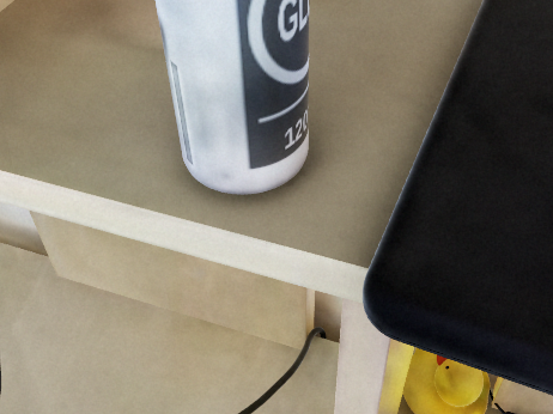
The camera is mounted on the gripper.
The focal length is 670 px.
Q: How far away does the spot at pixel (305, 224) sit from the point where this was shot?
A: Roughly 20.4 cm.
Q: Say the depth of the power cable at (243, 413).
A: Roughly 54.5 cm.
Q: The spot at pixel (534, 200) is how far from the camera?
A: Roughly 19.1 cm.
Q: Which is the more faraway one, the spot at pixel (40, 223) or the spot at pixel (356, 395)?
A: The spot at pixel (40, 223).
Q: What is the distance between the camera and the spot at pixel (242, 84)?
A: Roughly 17.9 cm.
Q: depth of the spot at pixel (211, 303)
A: Roughly 70.4 cm.
